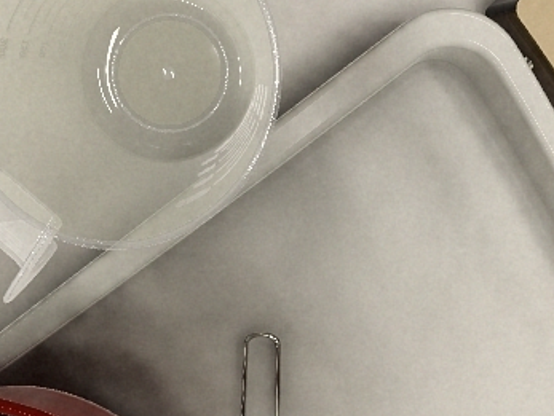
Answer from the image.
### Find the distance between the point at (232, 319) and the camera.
21.6 cm or so.

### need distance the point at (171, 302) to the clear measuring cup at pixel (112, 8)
Approximately 12.0 cm.

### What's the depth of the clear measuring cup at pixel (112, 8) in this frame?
That's 18.0 cm.

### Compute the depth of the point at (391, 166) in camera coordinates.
Close to 20.0 cm.

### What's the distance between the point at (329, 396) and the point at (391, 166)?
It comes to 10.7 cm.

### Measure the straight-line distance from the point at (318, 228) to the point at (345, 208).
I'd say 1.3 cm.

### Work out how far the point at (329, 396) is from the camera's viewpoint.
Maybe 22.7 cm.

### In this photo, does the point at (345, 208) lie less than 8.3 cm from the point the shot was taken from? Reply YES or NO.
NO

